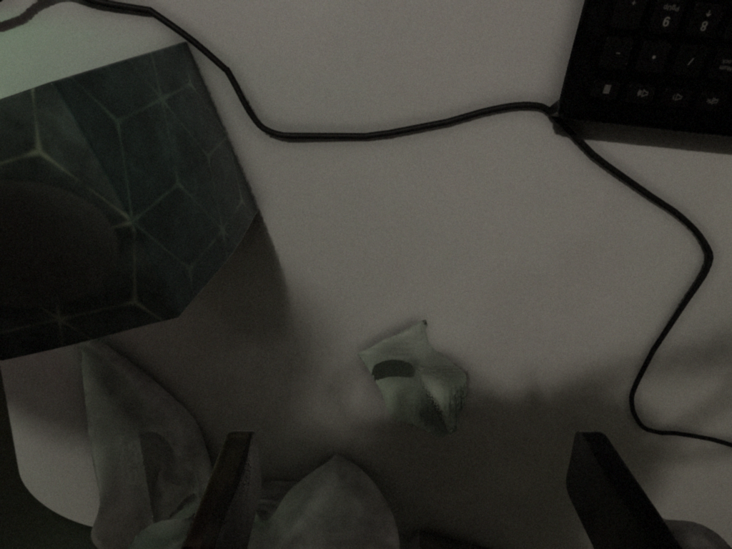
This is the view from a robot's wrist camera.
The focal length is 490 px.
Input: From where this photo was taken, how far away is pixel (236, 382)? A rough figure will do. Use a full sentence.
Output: From where the picture was taken, pixel (236, 382) is about 42 centimetres away.
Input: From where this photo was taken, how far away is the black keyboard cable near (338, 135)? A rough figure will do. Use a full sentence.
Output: From where the picture was taken, the black keyboard cable near (338, 135) is about 30 centimetres away.
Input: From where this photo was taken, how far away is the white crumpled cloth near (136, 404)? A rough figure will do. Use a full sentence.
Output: From where the picture was taken, the white crumpled cloth near (136, 404) is about 42 centimetres away.
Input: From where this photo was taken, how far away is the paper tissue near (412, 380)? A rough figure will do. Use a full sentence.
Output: From where the picture was taken, the paper tissue near (412, 380) is about 40 centimetres away.
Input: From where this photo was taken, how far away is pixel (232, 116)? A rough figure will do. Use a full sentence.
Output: From where the picture was taken, pixel (232, 116) is about 30 centimetres away.
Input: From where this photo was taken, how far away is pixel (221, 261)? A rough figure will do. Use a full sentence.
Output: From where the picture was taken, pixel (221, 261) is about 27 centimetres away.
